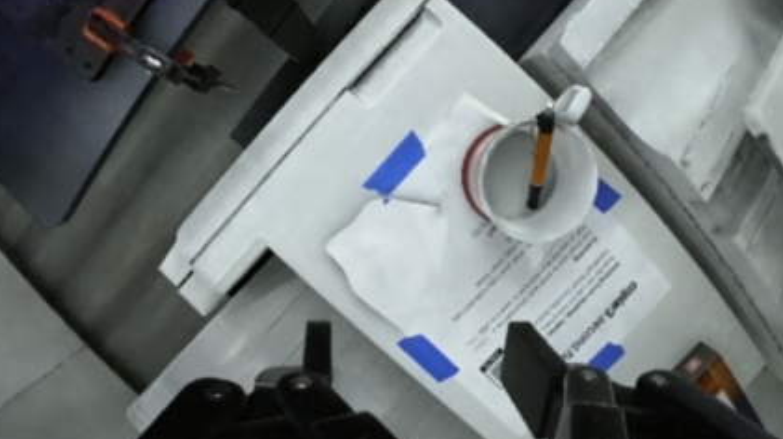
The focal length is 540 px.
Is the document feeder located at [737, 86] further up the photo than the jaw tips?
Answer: Yes.
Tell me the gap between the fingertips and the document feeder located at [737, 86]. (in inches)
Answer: Roughly 17 inches.
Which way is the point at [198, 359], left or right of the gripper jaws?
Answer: Hmm, left.
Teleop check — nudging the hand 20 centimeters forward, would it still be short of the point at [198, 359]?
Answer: Yes
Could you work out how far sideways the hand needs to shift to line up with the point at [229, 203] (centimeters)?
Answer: For the point at [229, 203]: 12 centimeters to the left.
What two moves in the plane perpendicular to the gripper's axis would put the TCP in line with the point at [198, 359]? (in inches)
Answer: The sideways and vertical offset from the gripper's axis to the point at [198, 359] is 7 inches to the left and 8 inches down.
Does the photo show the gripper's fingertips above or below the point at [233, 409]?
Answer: In the photo, the gripper's fingertips are above the point at [233, 409].
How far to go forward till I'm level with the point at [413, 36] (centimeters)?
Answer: 34 centimeters in the pointing direction.
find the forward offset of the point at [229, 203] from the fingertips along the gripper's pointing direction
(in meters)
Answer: Approx. 0.33 meters.
